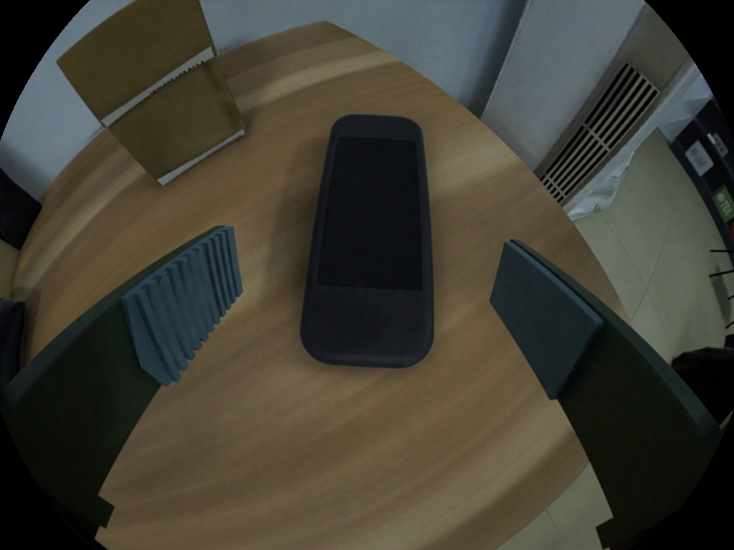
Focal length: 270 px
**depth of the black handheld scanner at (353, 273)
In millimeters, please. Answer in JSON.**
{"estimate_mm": 122}

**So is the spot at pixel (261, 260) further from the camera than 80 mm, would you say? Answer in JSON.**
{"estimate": true}

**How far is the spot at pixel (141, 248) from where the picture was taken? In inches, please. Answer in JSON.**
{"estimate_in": 6.0}

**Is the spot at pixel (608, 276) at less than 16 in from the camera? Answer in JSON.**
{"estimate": false}

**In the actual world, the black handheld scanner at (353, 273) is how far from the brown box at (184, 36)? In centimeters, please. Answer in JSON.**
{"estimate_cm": 17.9}

